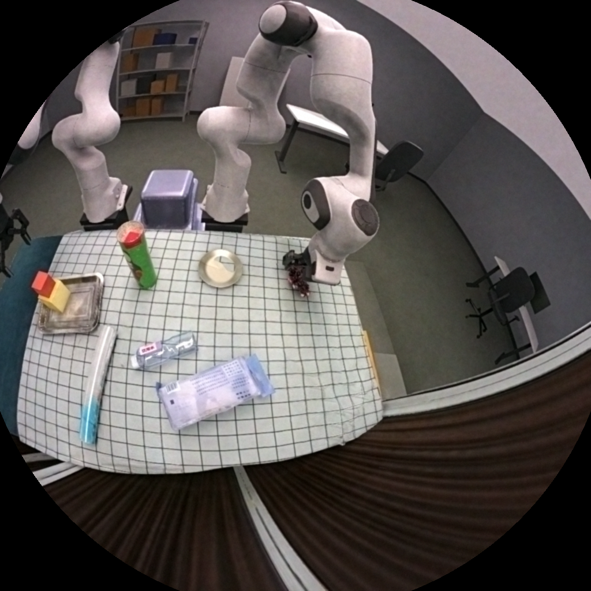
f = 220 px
Along the camera's viewing axis, the point at (220, 415) is 0.45 metres out.
The camera sees the green can at (148, 279) at a depth of 0.49 metres.
The estimated depth of the tray at (89, 295) from the camera is 0.43 metres.
The segment joining the green can at (148, 279) and the plate at (207, 264) has a length of 0.19 metres.
Between the point at (341, 434) and the yellow block at (62, 293), the distance is 0.90 metres.
The z-distance from the camera to the clear plastic water bottle at (144, 355) is 0.40 metres.
In this photo, of the plate at (207, 264) and the point at (294, 421), the one closer to the camera is the point at (294, 421).
